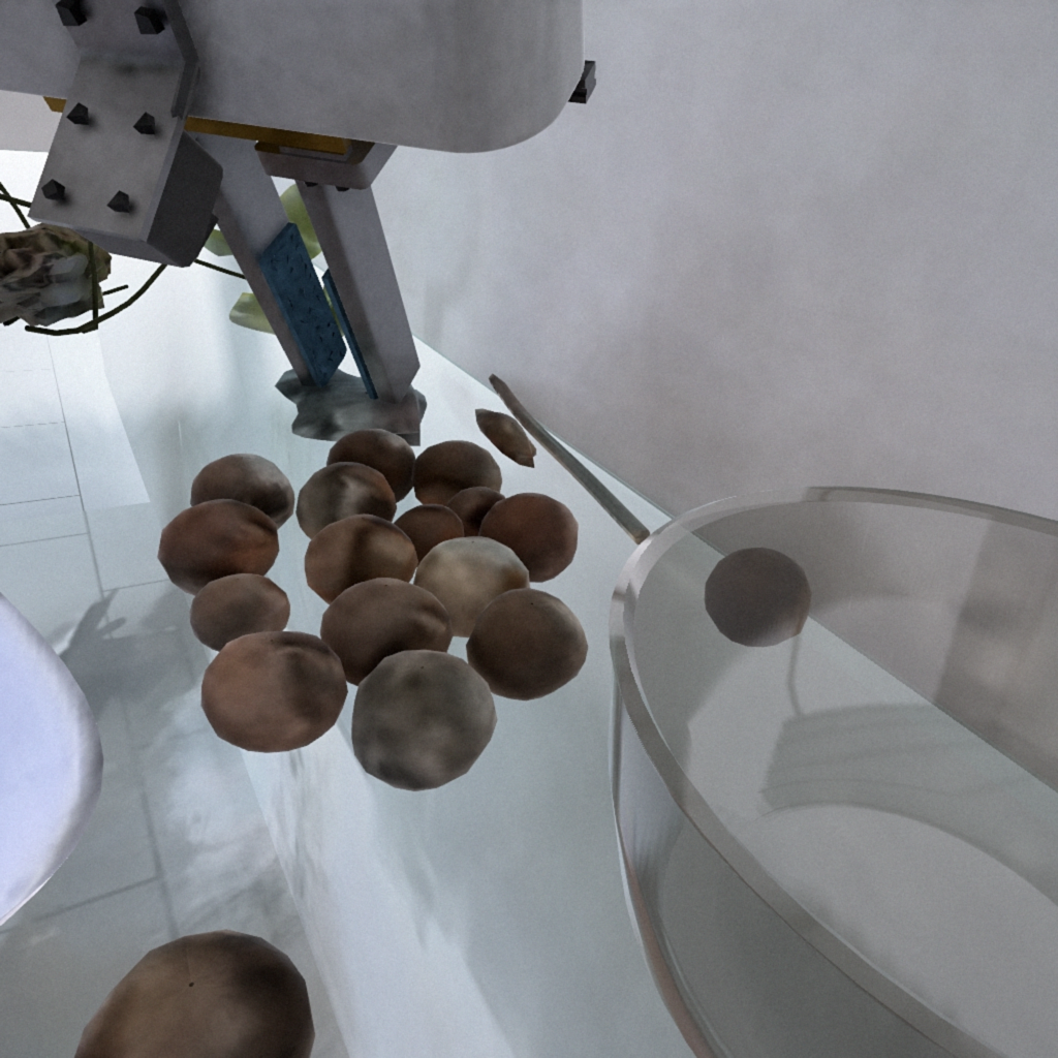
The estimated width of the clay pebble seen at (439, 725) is 23mm.
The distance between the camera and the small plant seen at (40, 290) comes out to 296mm.
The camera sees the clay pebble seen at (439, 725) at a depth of 121mm.
